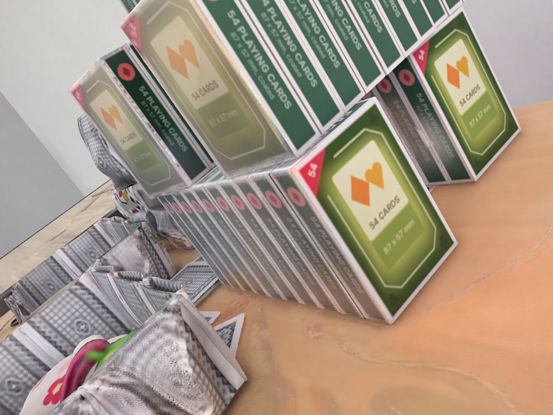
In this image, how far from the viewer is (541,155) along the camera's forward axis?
0.294 m

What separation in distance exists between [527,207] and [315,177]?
4.59 inches

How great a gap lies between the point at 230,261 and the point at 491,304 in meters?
0.181

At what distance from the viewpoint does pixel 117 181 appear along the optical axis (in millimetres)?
560

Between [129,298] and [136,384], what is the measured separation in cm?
11.1

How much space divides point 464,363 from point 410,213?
0.077m

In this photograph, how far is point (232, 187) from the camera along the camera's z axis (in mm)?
268

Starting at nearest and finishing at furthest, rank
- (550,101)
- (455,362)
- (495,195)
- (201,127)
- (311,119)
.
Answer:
(455,362)
(311,119)
(201,127)
(495,195)
(550,101)

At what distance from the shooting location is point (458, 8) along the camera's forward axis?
30.8cm

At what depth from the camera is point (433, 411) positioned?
7.28 inches

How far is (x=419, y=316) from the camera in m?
0.234

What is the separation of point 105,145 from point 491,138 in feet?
1.246

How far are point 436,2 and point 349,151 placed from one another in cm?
13.0

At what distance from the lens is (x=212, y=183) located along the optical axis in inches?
11.24

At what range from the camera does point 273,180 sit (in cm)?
23.1

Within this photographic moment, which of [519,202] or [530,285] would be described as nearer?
[530,285]

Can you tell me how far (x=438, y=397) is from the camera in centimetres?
18.9

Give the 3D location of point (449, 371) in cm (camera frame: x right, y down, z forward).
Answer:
(6.6, 6.3, 19.7)

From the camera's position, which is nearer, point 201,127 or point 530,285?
point 530,285

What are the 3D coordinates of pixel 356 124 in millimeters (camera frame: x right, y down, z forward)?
(36, -38, 232)

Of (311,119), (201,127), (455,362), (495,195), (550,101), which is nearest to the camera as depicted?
(455,362)

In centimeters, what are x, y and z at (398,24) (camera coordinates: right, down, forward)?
(6.5, -9.7, 27.1)

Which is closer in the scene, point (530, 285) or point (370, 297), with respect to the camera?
point (530, 285)
